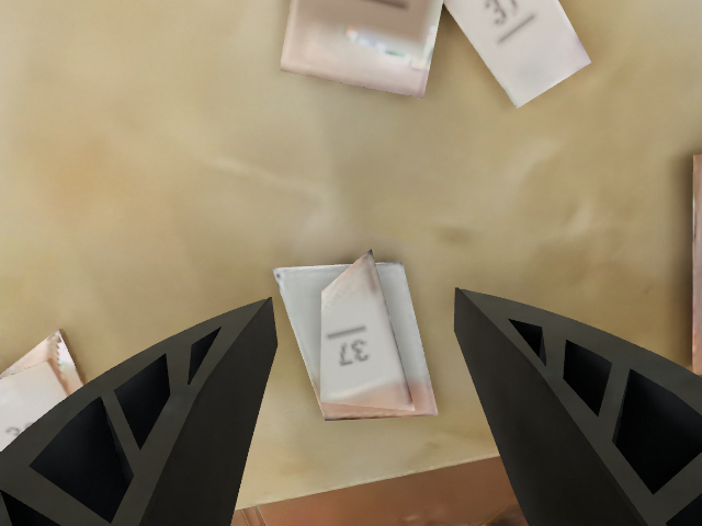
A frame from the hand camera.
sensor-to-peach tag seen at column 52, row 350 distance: 16.3 cm
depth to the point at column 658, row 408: 7.5 cm
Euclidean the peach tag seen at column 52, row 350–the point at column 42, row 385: 1.1 cm
